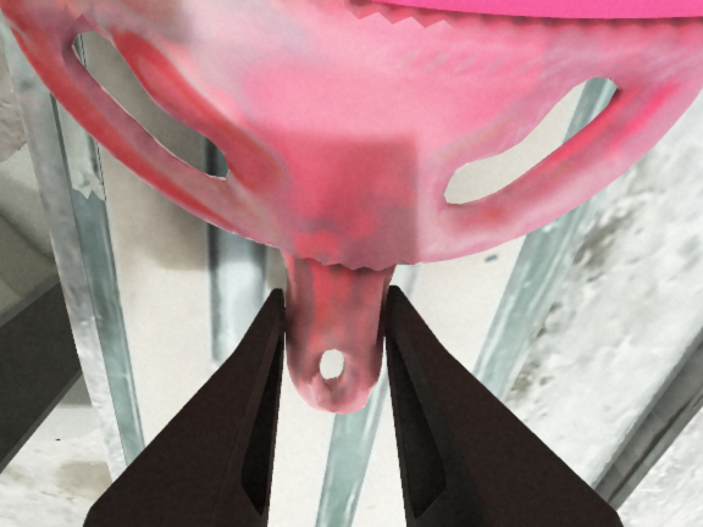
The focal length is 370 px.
Of the point at (267, 209) and the point at (426, 50), the one sitting further away is the point at (267, 209).
The point at (106, 358) appears at a camera distance of 17.8 cm.
The point at (166, 54) is at a depth of 8.0 cm.
The camera sees the point at (565, 20) at a depth of 7.9 cm.
From where the picture was taken, the point at (104, 120) is about 8.7 cm away.
